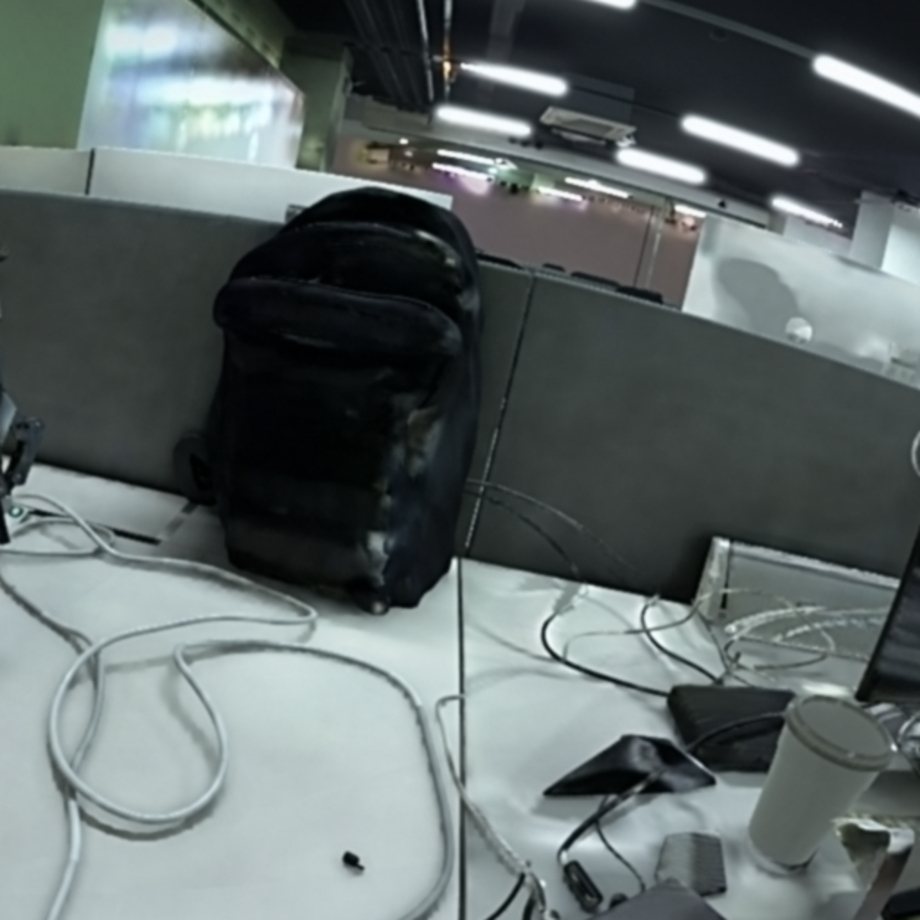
### What is the longest dimension of the black backpack?
18.0 inches.

### What's the depth to the black backpack?
30.2 inches.

### What's the actual width of the black backpack?
12.1 inches.

